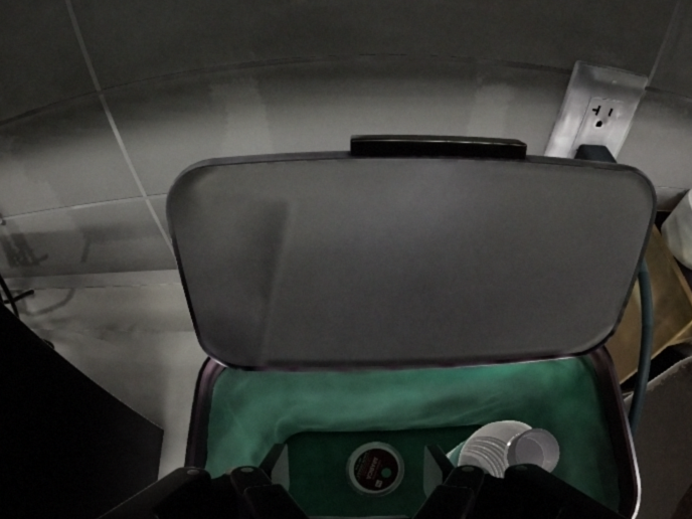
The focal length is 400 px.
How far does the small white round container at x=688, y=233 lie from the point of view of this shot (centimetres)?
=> around 24.1 cm
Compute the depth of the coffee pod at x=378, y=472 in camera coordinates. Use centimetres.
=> around 30.8 cm
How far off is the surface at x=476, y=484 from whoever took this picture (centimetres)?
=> around 10.8 cm
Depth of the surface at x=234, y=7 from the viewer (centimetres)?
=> around 19.2 cm
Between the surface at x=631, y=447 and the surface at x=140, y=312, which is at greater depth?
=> the surface at x=140, y=312
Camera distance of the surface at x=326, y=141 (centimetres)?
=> around 27.4 cm
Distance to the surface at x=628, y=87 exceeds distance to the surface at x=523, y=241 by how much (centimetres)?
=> around 5.5 cm
